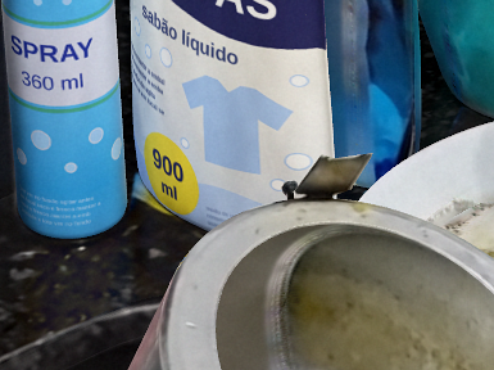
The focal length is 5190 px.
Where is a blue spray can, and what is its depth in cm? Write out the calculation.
Position in the image: (59, 129)
Edges: (10, 121), (121, 114)
Apparent size = √((121 − 10)² + (121 − 114)²) = 111 px
Real size ≈ 5.5 cm
Distance from the camera = focal length × real size / apparent size = 5190 × 5.5 / 111 = 257.2 cm
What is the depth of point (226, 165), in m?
2.541
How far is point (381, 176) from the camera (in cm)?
259.0
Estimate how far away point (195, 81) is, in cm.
252.9
